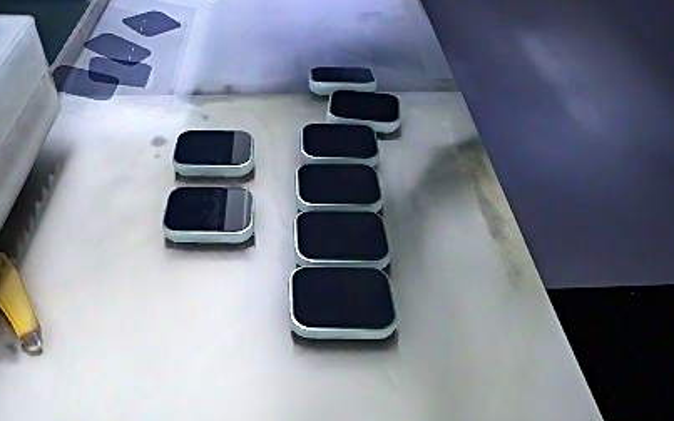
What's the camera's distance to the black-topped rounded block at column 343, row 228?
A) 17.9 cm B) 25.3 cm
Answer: B
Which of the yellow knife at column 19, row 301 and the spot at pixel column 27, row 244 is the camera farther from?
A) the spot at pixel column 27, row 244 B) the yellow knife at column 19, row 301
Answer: A
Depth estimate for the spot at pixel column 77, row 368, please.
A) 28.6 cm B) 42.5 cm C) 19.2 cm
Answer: C
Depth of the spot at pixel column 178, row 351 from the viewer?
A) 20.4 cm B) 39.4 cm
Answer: A
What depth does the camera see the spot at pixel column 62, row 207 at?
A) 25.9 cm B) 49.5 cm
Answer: A
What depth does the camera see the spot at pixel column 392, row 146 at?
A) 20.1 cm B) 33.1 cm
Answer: B
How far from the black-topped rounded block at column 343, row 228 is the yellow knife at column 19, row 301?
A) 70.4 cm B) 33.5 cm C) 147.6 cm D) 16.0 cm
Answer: D
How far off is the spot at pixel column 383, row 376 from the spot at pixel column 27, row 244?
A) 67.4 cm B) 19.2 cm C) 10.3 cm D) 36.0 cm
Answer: B
